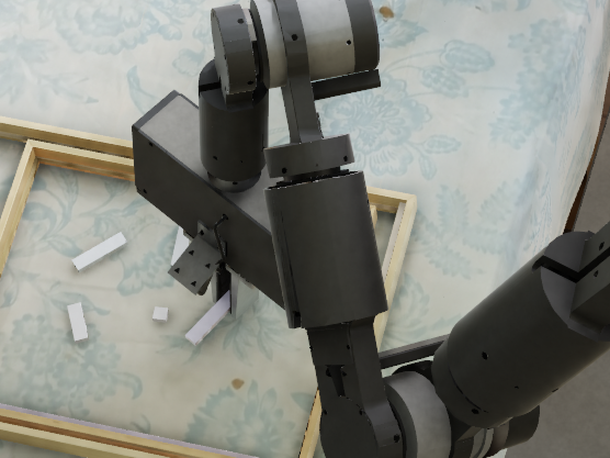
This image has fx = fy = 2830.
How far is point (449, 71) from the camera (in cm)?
218.9
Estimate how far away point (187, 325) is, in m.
2.093
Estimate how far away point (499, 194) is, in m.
2.133
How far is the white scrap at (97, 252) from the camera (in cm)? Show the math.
True size ~ 4.3 cm
Opposite edges: (74, 266), (124, 237)
Size in pixels = sqrt((124 - 74)**2 + (266 - 237)**2) = 58 px
Distance = focal length * true size / size in pixels = 2830 * 4.3 / 58 = 209.8 cm
